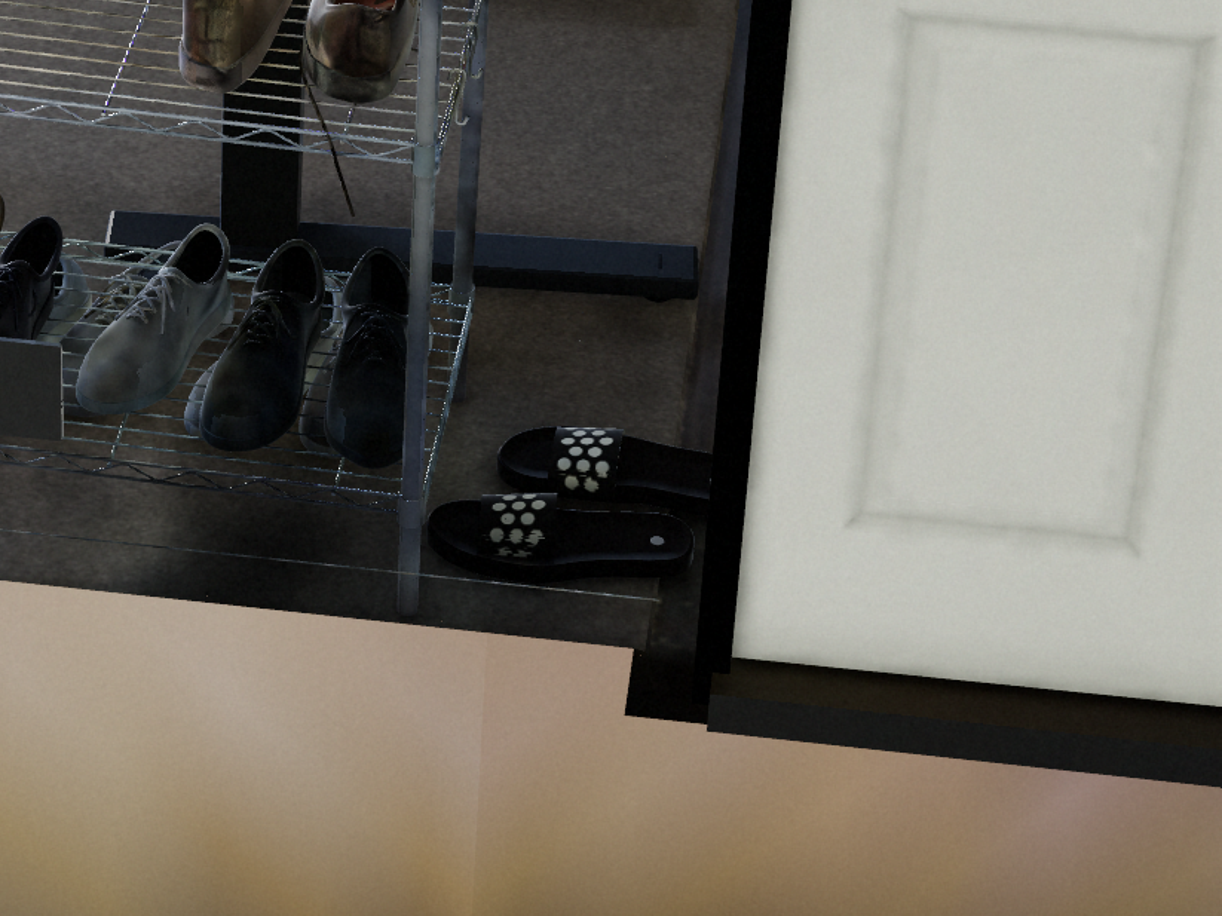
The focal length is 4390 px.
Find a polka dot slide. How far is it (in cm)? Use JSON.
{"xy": [588, 544], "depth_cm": 472.0}
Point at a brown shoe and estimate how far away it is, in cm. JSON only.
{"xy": [349, 64], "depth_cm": 437.1}
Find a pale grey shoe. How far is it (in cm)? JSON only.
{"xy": [186, 309], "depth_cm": 470.4}
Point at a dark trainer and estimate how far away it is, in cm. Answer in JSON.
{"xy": [263, 382], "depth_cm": 461.7}
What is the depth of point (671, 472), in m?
4.834
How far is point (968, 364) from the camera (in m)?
4.300
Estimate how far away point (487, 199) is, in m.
5.314
